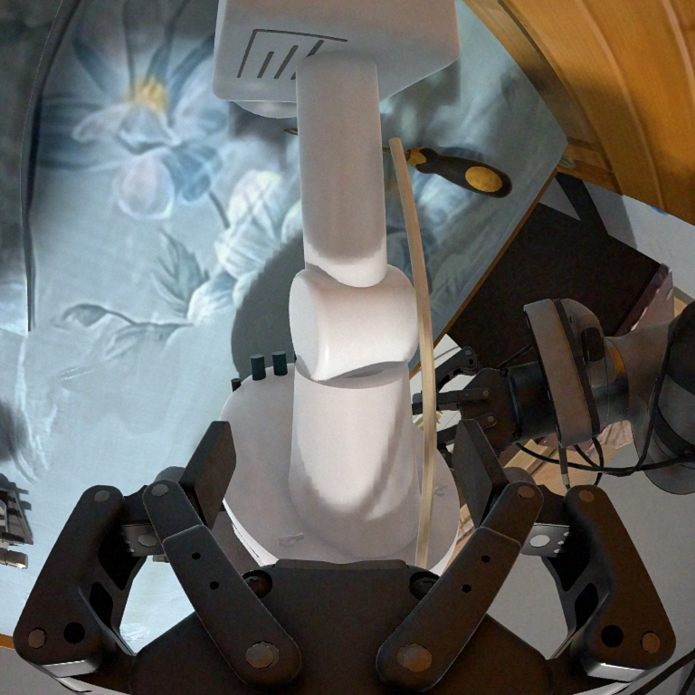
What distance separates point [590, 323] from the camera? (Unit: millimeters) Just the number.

251

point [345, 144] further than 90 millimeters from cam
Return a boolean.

true

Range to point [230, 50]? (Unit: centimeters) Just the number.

9.9

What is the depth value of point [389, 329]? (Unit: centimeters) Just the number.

14.1

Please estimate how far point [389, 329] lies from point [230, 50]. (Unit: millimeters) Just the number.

132

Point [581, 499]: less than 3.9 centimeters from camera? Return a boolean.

false

